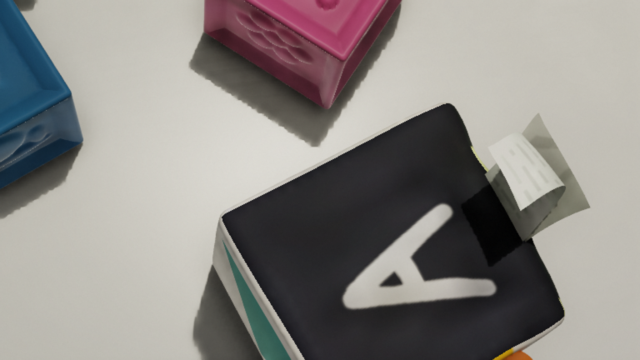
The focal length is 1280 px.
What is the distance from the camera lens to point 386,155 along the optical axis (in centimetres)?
37.1

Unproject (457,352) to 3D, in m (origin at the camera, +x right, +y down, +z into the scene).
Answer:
(0.038, 0.048, 0.358)

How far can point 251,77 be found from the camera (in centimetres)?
45.6

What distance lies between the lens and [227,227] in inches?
14.27

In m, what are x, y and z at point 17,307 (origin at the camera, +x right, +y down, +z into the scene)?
(-0.101, 0.042, 0.427)

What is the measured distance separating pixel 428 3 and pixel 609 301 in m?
0.126

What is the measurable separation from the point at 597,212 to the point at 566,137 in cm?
2.9

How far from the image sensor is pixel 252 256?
1.179 ft

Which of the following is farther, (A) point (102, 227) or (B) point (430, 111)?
(A) point (102, 227)

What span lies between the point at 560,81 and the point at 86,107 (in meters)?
0.171

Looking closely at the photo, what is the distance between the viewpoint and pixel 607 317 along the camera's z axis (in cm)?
44.7

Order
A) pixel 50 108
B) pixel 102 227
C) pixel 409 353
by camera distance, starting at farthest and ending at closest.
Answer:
pixel 102 227, pixel 50 108, pixel 409 353

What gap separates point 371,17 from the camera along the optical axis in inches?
16.10

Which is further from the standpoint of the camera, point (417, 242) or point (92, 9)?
point (92, 9)

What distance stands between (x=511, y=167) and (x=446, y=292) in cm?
4.3

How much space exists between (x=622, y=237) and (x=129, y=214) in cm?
17.4

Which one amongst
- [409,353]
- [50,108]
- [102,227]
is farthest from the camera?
[102,227]

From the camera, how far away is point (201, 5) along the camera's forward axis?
1.513ft

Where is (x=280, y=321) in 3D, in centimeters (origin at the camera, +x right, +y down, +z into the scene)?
(-1.1, 3.9, 35.7)

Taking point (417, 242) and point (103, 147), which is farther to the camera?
point (103, 147)

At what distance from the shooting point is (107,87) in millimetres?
450

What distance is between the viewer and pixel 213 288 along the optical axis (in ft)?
1.429

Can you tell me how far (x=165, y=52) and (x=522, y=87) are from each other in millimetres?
130
